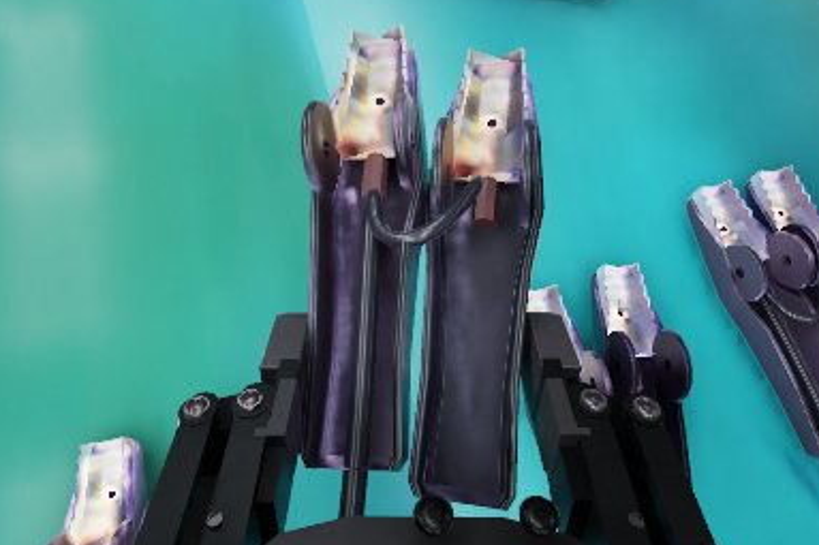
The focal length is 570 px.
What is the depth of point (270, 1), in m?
0.336
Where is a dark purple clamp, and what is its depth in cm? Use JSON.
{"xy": [385, 135], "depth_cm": 16.1}
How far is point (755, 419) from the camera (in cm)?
23.7
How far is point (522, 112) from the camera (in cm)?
15.7
